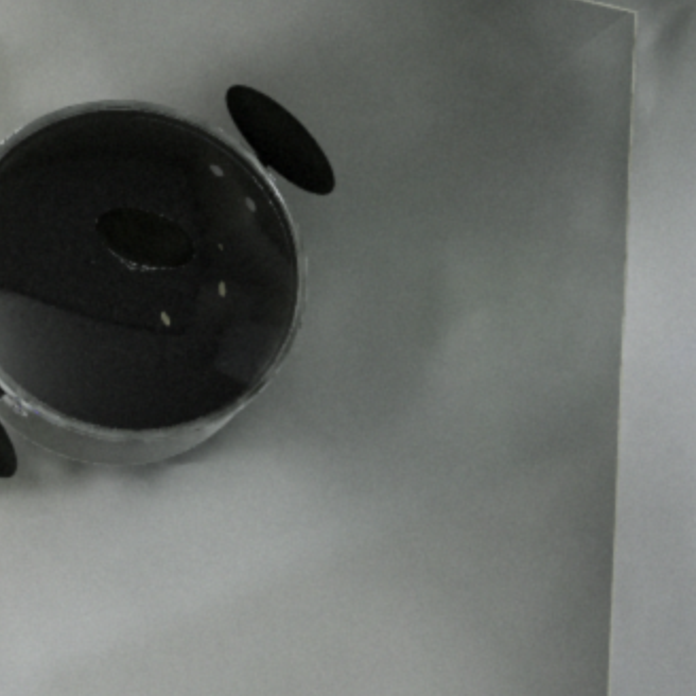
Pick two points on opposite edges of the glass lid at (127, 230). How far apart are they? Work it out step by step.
Real size: about 22.9 cm
Edges: (127, 100), (127, 440)
Size in the image = 440 - 100 = 340 px
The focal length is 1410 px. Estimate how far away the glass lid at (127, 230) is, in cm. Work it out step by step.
Distance from the camera = focal length * real size / size in the image = 1410 * 22.9 / 340 = 95.0 cm
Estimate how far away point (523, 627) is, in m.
0.98
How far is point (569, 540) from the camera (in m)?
1.01
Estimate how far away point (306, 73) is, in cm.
110.3
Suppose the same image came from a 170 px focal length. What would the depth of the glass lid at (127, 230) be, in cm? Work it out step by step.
Distance from the camera = focal length * real size / size in the image = 170 * 22.9 / 340 = 11.4 cm
